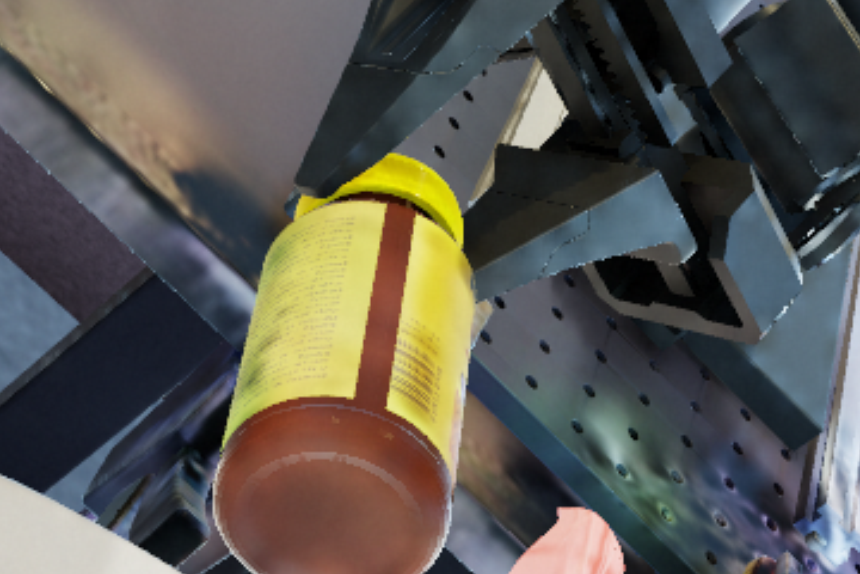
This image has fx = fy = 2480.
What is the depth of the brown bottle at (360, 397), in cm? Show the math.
Physical span ≈ 4.8 cm
Edges: (239, 372), (460, 419)
Span in the image = √((460 - 239)² + (419 - 372)²) = 226 px
Depth = focal length · physical span / span in the image = 2480 · 4.8 / 226 = 52.7 cm
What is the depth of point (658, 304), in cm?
66.3
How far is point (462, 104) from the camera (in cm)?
103.5
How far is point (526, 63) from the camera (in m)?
1.096
